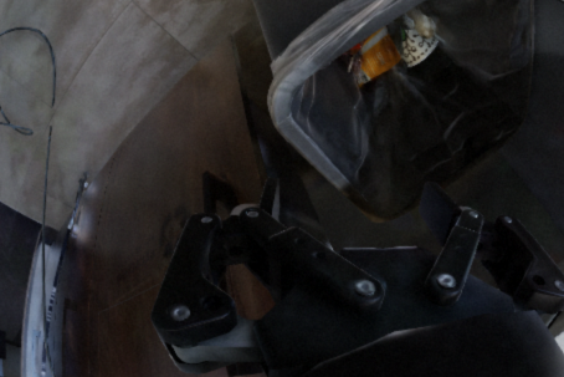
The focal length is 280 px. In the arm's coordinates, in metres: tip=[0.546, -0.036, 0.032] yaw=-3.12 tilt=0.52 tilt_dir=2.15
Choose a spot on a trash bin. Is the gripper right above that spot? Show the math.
Trash bin: at (476, 31)
Going straight down, the gripper lands at: (296, 81)
Offset right in the image ≈ 0.319 m
Offset up in the image ≈ 0.033 m
Image right, in the arm's axes = (cos(yaw), sin(yaw)) = (cos(-3.12), sin(-3.12)) = (-1.000, -0.022)
Image up, in the arm's axes = (-sin(yaw), cos(yaw)) = (0.022, -1.000)
Move = offset right × image right + offset up × image up = 0.319 × (-1.000, -0.022) + 0.033 × (0.022, -1.000) = (-0.318, -0.040) m
Goal = tip + move = (0.546, -0.036) + (-0.318, -0.040) = (0.228, -0.076) m
Distance to move = √((-0.318)² + (-0.040)²) = 0.321 m
Lined up (within 0.02 m)? 0.321 ≥ 0.02, so no
